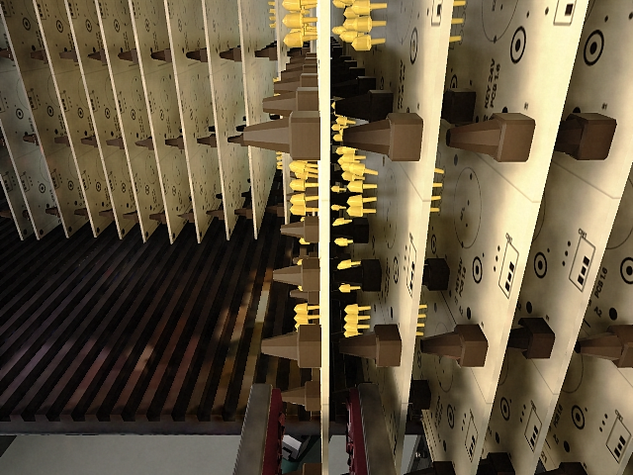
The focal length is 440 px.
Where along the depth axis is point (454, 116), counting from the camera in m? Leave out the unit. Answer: 0.114
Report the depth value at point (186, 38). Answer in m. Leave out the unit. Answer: 0.279
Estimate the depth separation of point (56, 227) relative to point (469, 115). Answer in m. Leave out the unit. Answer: 0.219
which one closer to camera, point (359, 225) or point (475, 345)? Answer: point (475, 345)
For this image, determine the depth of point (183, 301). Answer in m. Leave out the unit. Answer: 0.250
